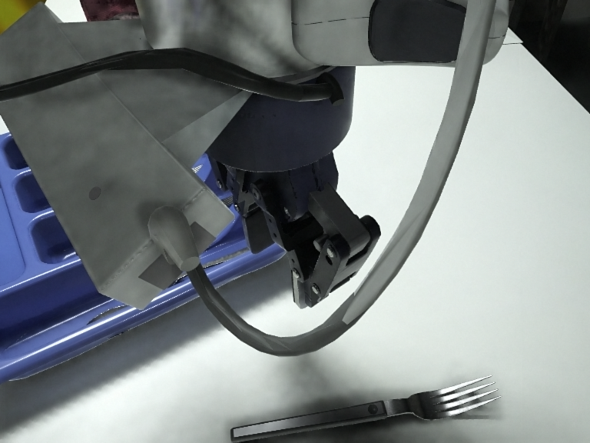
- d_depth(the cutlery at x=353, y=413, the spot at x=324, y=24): 0.198 metres
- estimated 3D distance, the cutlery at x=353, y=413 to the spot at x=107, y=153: 0.275 metres
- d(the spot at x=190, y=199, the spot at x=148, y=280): 0.026 metres
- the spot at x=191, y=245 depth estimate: 0.115 metres
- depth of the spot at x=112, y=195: 0.134 metres
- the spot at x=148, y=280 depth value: 0.132 metres
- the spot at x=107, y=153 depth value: 0.141 metres
